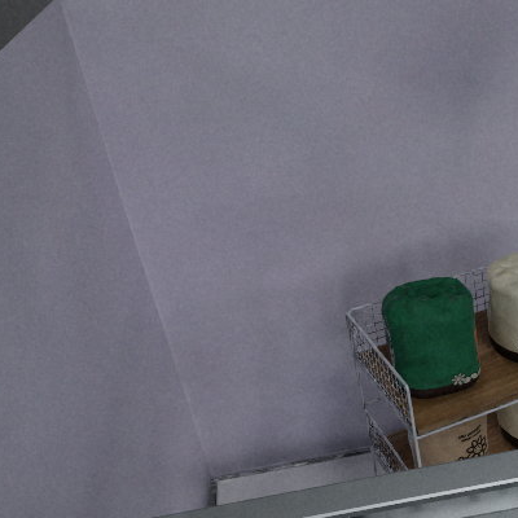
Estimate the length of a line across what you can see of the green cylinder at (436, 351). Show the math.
True size ≈ 14.9 cm
Opposite edges: (422, 279), (445, 394)
Size in the image = sqrt((445 - 422)^2 + (394 - 279)^2) = 117 px
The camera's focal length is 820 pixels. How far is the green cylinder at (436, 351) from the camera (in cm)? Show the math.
Depth = focal length * true size / size in the image = 820 * 14.9 / 117 = 104.4 cm
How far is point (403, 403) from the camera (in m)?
1.005
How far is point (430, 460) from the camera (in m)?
1.086
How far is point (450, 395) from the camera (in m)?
1.035
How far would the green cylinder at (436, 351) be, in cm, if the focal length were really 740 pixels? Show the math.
Depth = focal length * true size / size in the image = 740 * 14.9 / 117 = 94.2 cm
